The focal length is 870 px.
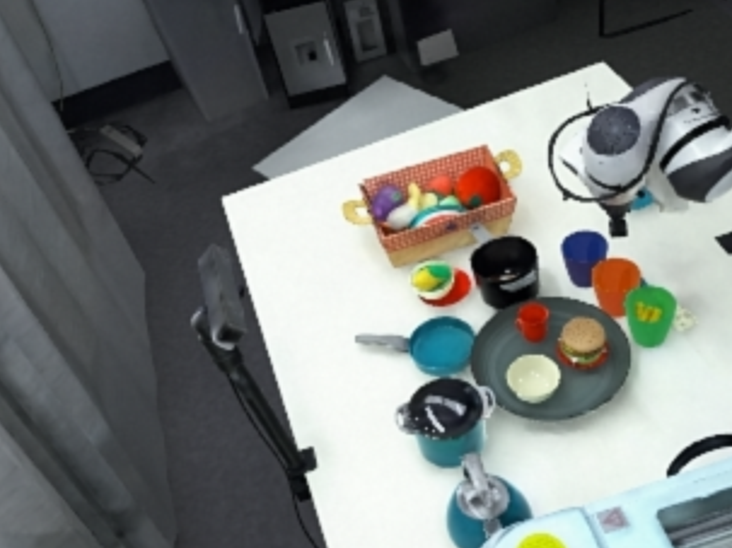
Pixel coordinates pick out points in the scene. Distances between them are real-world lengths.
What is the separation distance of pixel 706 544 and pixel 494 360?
0.52m

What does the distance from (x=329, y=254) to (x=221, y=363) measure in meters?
0.58

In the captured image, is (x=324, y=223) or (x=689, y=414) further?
(x=324, y=223)

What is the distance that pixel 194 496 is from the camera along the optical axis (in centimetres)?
230.4

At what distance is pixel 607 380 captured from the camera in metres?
1.35

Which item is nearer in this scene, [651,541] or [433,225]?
[651,541]

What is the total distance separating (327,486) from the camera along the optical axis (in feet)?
4.36

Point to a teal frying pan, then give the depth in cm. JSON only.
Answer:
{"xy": [433, 358], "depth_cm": 146.1}

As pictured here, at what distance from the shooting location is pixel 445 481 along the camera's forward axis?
1294 millimetres

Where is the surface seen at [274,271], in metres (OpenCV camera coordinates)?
(-0.180, -0.003, 1.698)

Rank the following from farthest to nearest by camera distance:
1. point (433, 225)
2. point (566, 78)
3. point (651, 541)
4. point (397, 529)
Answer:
1. point (566, 78)
2. point (433, 225)
3. point (397, 529)
4. point (651, 541)

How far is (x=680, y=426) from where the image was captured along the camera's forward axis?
1.28m

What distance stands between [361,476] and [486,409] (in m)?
0.22

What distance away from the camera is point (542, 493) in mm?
1249

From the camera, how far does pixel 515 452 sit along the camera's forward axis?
1.30 metres

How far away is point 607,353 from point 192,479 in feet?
4.47

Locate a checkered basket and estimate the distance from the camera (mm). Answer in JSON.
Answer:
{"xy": [455, 230], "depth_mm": 1586}

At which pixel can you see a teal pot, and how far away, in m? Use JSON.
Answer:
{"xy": [474, 445], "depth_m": 1.286}

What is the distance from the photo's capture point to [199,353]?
8.763 ft

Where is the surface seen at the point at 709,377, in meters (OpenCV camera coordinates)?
(0.524, 0.160, 1.330)

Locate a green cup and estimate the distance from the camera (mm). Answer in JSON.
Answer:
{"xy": [651, 298], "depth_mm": 1392}
